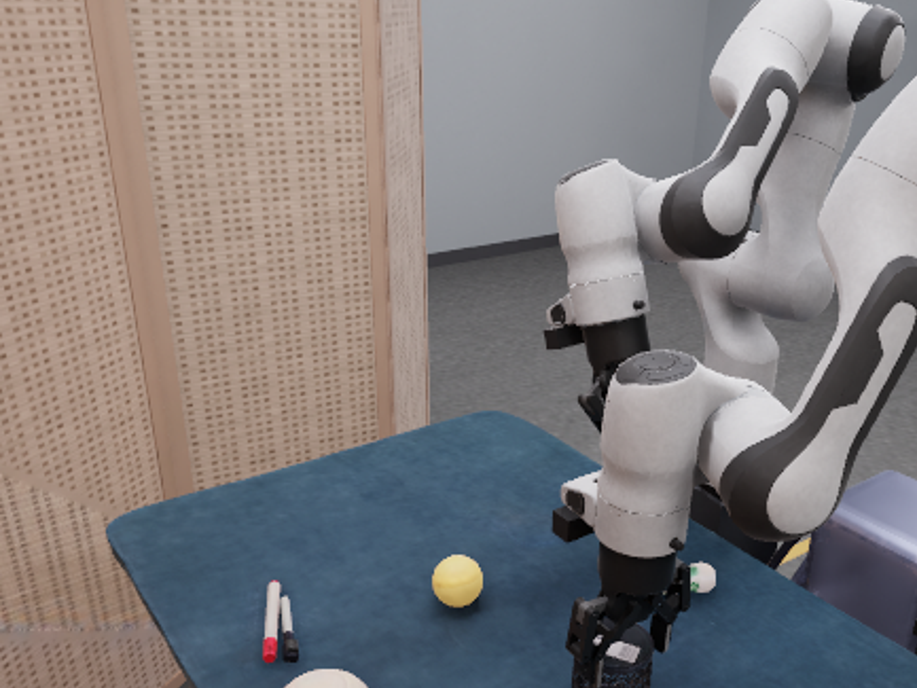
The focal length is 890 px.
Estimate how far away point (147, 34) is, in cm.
147.9
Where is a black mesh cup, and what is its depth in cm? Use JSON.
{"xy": [617, 663], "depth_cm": 89.0}
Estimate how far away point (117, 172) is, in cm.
151.4
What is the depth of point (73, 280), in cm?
147.1
